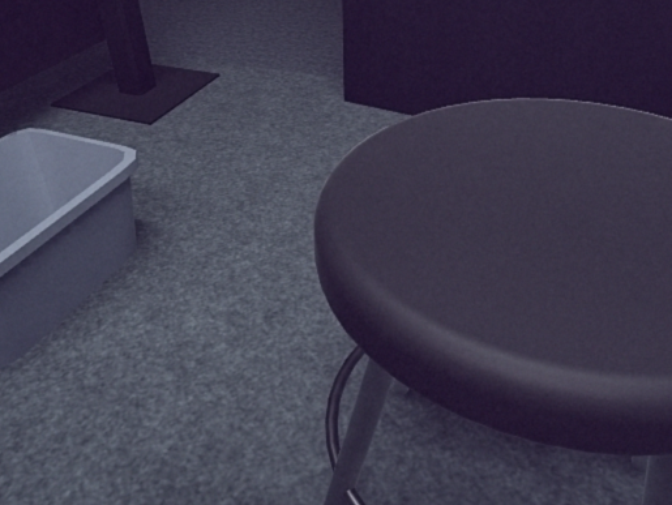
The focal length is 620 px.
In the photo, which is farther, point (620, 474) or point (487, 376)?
point (620, 474)

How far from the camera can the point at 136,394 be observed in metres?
0.842

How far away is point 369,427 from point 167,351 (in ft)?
1.666

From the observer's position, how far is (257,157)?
1.360 metres

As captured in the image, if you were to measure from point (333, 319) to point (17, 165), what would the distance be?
2.085 ft

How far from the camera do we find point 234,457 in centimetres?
76.2

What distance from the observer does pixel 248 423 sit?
2.632 feet

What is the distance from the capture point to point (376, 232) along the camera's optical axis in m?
0.399

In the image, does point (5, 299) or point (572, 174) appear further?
point (5, 299)

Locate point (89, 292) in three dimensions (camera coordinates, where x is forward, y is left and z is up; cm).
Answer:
(100.7, 40.5, -6.6)

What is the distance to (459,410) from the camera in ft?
1.102

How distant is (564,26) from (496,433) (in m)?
0.866

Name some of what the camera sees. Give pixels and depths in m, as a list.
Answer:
- stool [479,212]: 0.411 m

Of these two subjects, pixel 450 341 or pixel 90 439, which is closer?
pixel 450 341

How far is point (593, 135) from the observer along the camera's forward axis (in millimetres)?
492

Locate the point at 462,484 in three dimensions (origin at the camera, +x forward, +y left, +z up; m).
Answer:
(0.730, -0.147, -0.271)

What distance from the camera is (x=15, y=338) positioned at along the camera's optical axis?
878mm

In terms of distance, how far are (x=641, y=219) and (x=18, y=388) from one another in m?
0.810
